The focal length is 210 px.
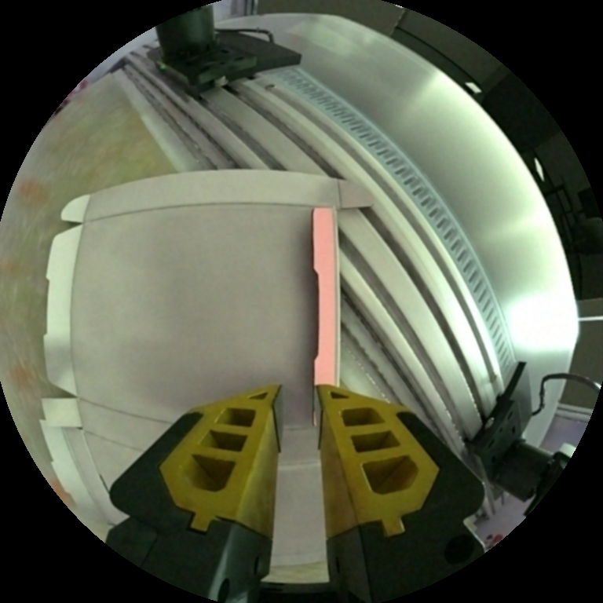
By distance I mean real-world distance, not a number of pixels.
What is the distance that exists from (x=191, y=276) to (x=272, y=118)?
0.148 meters

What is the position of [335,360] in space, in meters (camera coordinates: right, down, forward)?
(0.019, 0.033, 0.115)

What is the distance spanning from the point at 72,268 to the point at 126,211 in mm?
62

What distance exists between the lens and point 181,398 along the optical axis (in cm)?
10.0

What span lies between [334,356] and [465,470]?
0.295 feet

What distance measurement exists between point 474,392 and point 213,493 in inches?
8.86

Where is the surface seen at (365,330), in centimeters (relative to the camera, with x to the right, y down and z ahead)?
(4.4, 2.0, 14.3)

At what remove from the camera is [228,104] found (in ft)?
0.399

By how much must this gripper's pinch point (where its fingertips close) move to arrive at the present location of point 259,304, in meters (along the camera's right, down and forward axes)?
(-0.022, -0.034, 0.026)

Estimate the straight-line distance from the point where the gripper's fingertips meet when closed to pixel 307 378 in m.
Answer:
0.028

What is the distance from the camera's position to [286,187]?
119 millimetres

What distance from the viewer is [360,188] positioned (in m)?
0.122

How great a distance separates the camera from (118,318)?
97mm

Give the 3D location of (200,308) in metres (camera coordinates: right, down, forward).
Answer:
(-0.054, 0.004, 0.106)

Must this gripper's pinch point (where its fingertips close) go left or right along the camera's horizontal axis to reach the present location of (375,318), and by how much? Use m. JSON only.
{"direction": "right", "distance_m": 0.045}

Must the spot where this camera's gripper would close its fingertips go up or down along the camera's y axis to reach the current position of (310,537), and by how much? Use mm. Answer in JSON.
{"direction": "down", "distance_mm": 162}

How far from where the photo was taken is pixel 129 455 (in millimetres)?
87

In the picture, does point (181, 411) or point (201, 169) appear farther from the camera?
point (201, 169)

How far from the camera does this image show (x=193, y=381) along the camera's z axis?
102 mm

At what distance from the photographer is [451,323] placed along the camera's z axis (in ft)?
0.444

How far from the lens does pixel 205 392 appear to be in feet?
0.337

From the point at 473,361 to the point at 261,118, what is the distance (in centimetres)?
26.8

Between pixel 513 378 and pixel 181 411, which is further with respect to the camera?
pixel 513 378

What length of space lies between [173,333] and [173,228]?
61 millimetres

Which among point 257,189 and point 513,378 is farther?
point 513,378
